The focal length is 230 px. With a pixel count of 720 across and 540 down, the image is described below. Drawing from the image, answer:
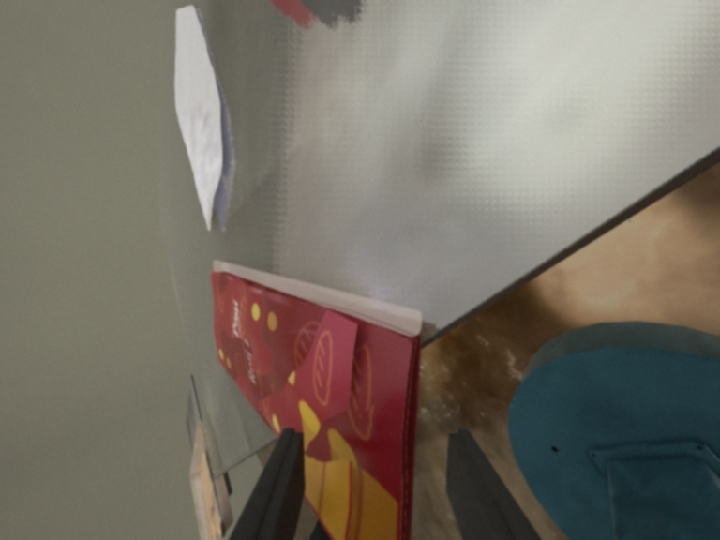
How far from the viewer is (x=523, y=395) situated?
1.955ft

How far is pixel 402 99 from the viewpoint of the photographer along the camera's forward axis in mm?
81

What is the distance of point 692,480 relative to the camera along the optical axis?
14.71 inches

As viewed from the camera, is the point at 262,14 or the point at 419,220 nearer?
the point at 419,220

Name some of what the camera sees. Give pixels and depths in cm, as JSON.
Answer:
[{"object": "white sheet", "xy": [190, 52], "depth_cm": 27.2}]

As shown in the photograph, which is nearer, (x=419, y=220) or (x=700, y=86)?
(x=700, y=86)

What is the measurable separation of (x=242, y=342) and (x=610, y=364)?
2.327ft

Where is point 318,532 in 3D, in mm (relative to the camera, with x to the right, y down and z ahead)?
(-24, 150, 129)

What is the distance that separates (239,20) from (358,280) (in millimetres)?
227

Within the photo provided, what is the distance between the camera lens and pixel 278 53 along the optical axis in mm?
137

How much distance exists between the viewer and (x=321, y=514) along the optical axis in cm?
11.4

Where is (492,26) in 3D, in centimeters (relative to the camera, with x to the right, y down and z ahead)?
(3.5, -6.5, 6.0)

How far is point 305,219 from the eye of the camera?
0.430 feet

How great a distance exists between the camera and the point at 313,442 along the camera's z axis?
120mm

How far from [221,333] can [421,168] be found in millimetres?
249

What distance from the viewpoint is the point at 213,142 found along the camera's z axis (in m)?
0.235

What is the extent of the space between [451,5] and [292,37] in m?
0.100
